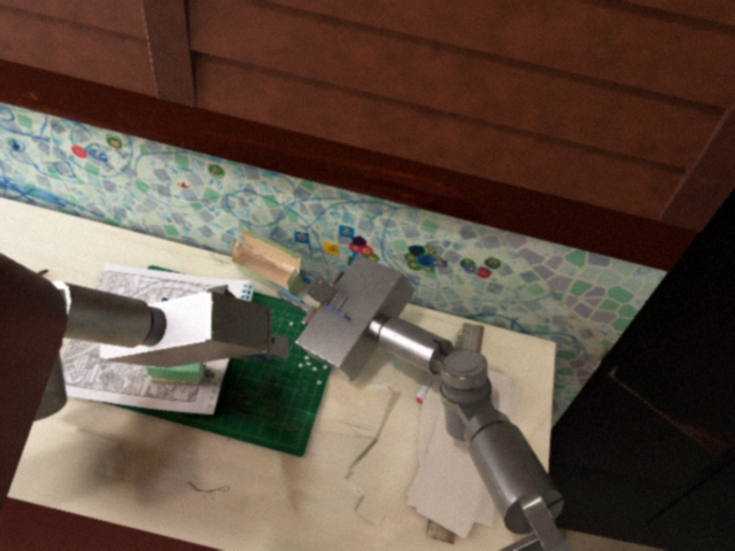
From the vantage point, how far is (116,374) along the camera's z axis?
0.848 metres

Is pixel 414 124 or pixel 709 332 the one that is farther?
pixel 709 332

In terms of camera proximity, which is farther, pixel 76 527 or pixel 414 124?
pixel 414 124

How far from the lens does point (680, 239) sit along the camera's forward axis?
0.770 metres

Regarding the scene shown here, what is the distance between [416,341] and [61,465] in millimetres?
440

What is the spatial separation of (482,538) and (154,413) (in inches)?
16.77

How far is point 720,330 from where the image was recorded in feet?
2.960

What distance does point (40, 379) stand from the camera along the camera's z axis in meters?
0.159

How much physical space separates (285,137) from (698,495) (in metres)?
1.063

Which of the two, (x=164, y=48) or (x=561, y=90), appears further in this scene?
(x=164, y=48)

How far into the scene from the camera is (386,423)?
85.5cm

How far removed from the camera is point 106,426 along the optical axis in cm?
81.1

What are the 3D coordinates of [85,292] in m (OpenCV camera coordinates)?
(-0.225, 0.013, 0.528)

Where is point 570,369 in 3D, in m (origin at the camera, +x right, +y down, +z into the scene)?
(0.311, 0.144, 1.016)

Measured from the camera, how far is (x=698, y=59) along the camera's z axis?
60.9 centimetres

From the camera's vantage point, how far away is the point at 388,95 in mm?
713

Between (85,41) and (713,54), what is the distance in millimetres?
664

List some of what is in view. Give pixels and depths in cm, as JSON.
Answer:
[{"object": "green cardboard box", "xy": [276, 261], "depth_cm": 92.3}]
